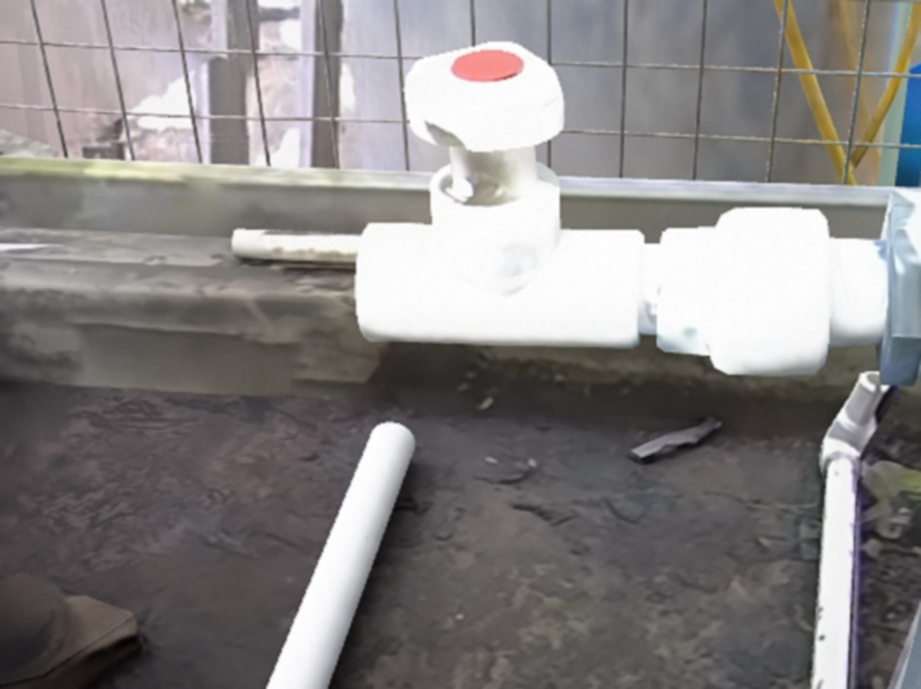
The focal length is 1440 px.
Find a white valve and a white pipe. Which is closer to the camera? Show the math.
White valve: at (489, 197), depth ≈ 45.2 cm
White pipe: at (327, 619), depth ≈ 84.4 cm
Compare the depths: 45.2 < 84.4
Closer to the camera: white valve
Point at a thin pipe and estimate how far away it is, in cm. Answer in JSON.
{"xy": [832, 638], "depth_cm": 83.2}
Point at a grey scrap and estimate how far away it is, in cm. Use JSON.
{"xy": [697, 434], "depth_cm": 104.1}
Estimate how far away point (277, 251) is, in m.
1.086
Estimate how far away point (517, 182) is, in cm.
45.1
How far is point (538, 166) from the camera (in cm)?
47.2
